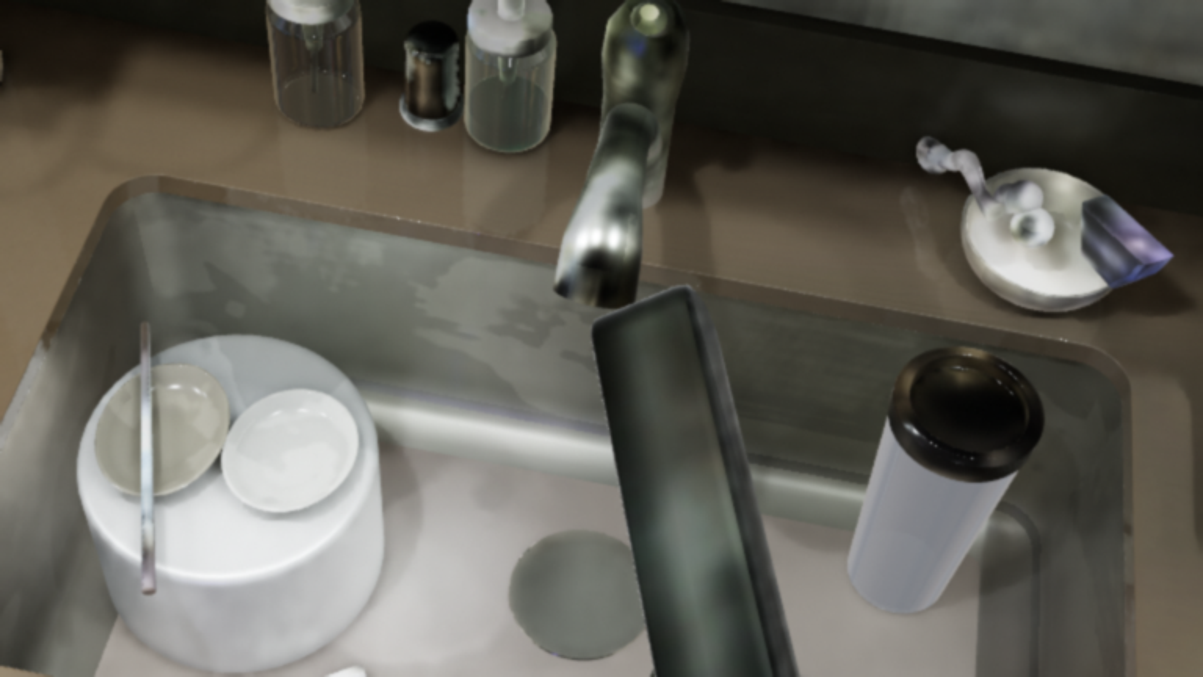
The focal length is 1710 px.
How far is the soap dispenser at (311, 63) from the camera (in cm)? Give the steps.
Real size ~ 6.4 cm
Edges: (271, 65), (363, 61)
Size in pixels = sqrt((363 - 271)**2 + (65 - 61)**2) = 92 px
Depth = focal length * real size / size in pixels = 1710 * 6.4 / 92 = 119.0 cm
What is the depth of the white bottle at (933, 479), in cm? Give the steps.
Real size ~ 9.1 cm
Edges: (880, 444), (989, 515)
Size in pixels = sqrt((989 - 880)**2 + (515 - 444)**2) = 130 px
Depth = focal length * real size / size in pixels = 1710 * 9.1 / 130 = 119.7 cm
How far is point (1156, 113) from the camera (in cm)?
119.2
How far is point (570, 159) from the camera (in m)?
1.245
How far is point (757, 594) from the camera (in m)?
0.461
